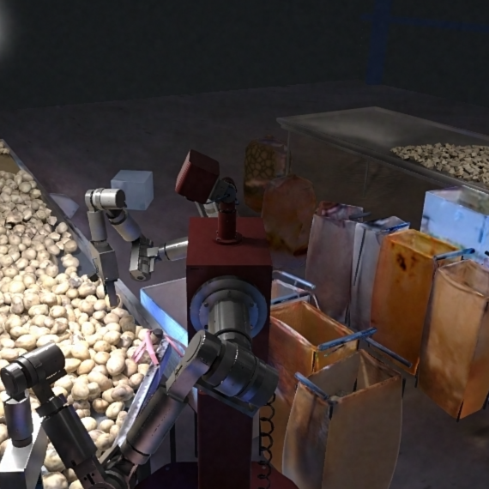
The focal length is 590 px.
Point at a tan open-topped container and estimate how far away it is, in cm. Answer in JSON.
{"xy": [341, 443], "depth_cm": 170.4}
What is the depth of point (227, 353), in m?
0.983
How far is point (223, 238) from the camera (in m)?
1.278
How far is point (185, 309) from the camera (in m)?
2.122
